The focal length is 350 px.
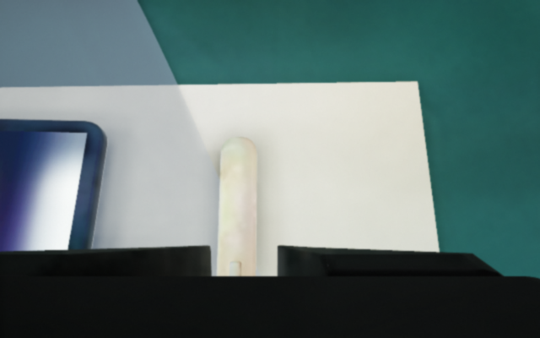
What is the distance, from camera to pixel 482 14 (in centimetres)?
19.5

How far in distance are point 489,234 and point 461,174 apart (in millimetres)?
31

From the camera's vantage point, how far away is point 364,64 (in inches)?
7.40

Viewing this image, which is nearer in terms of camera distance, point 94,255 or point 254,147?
point 94,255

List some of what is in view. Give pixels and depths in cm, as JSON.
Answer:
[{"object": "white utility knife", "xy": [233, 226], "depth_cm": 15.3}]

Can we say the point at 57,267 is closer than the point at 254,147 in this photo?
Yes

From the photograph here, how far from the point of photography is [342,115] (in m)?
0.18

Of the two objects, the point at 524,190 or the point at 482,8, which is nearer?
the point at 524,190

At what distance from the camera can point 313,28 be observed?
0.636 feet

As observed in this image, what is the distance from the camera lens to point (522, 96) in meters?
0.18

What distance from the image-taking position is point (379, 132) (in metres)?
0.18

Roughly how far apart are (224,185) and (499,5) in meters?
0.18

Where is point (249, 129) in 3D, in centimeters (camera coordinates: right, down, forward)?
(-1.0, -2.0, 17.7)

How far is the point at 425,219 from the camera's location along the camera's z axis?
16.5cm

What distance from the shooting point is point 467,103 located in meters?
0.18

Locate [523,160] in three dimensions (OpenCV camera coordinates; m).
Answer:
(0.127, -0.004, 0.174)

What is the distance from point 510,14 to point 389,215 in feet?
0.45

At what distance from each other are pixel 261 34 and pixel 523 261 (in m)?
0.17
